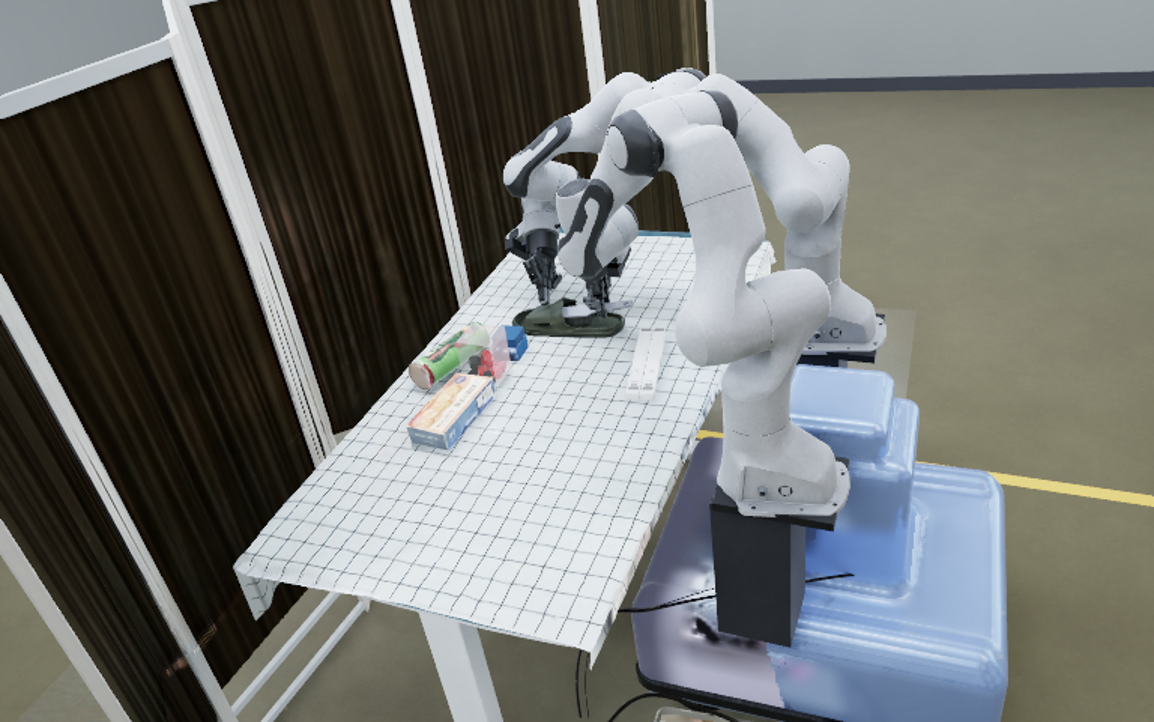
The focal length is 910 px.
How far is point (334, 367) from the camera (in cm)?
265.6
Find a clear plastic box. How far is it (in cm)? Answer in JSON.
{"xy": [475, 349], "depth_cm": 191.3}
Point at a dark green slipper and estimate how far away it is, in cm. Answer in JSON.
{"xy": [615, 322], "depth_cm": 209.8}
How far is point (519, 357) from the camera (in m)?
2.032
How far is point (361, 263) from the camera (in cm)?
252.4
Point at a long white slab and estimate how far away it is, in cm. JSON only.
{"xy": [639, 378], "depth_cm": 188.4}
